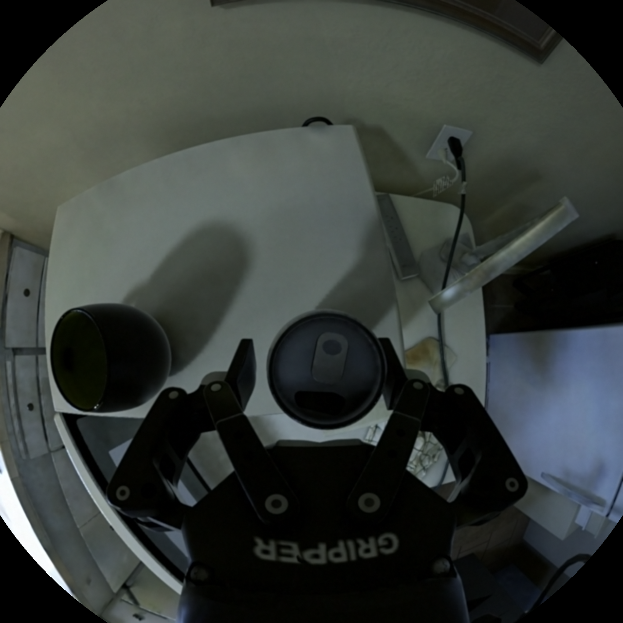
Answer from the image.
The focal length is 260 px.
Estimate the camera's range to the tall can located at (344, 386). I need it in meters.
It's roughly 0.113 m from the lens.
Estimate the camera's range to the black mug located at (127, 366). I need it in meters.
It's roughly 0.159 m from the lens.
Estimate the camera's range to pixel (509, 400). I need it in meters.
It's roughly 1.015 m from the lens.
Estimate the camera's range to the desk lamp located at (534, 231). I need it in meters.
It's roughly 0.269 m from the lens.
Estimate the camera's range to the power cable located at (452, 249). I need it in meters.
It's roughly 0.450 m from the lens.
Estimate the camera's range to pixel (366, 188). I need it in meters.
It's roughly 0.276 m from the lens.
